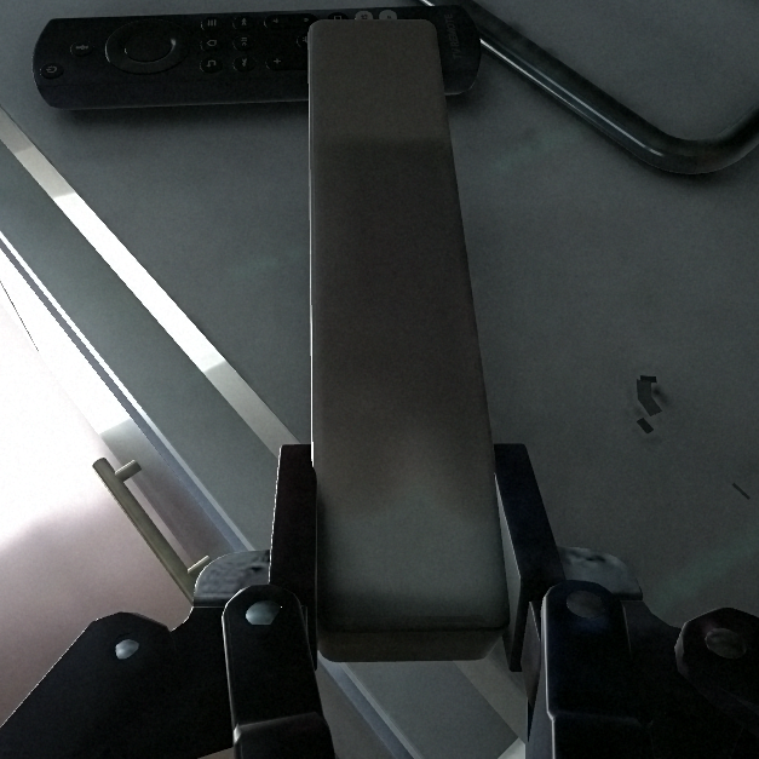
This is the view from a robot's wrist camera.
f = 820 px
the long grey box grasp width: 3.3 cm
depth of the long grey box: 15.6 cm
